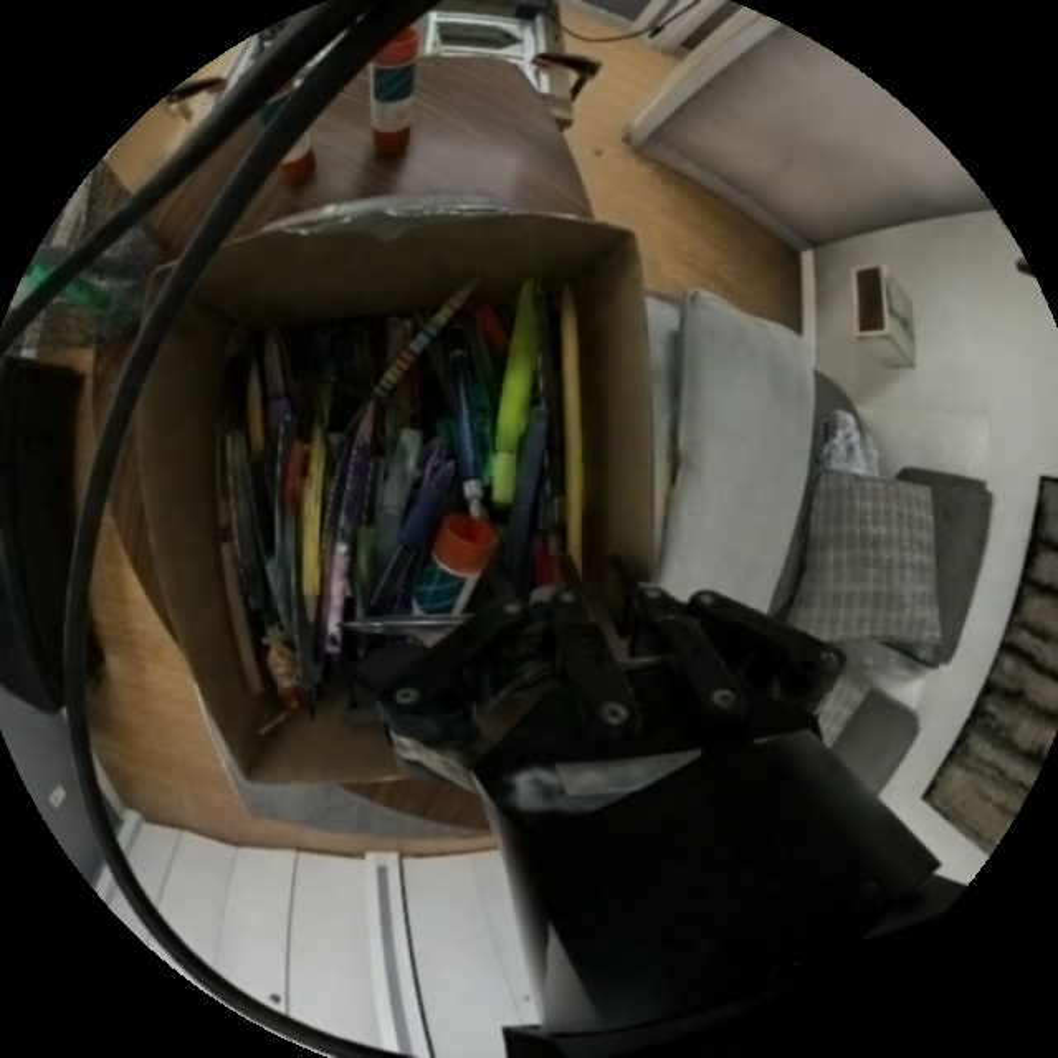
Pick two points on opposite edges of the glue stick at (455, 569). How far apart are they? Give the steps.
Real span ≈ 2.5 cm
Edges: (428, 560), (477, 578)
Span in the image = sqrt((477 - 428)^2 + (578 - 560)^2) = 52 px
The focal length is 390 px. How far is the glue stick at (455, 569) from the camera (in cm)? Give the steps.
Distance from the camera = focal length * real span / span in the image = 390 * 2.5 / 52 = 18.8 cm
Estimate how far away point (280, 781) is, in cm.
12.9
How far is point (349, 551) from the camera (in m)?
0.169
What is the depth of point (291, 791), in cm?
76.9
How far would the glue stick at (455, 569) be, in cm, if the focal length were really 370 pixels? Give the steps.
Distance from the camera = focal length * real span / span in the image = 370 * 2.5 / 52 = 17.8 cm
